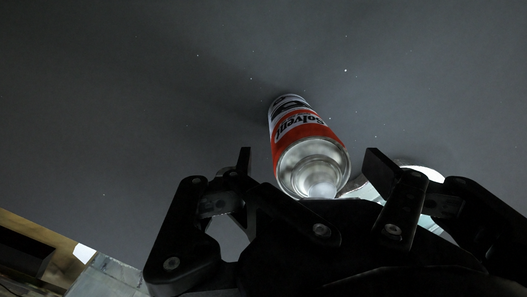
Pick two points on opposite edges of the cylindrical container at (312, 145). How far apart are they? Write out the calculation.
Actual size ≈ 4.9 cm
Opposite edges: (271, 150), (342, 142)
Size in the image = sqrt((342 - 271)^2 + (150 - 142)^2) = 71 px
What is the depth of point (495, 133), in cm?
28.2
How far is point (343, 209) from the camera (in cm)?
9.2
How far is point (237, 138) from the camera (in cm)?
28.3
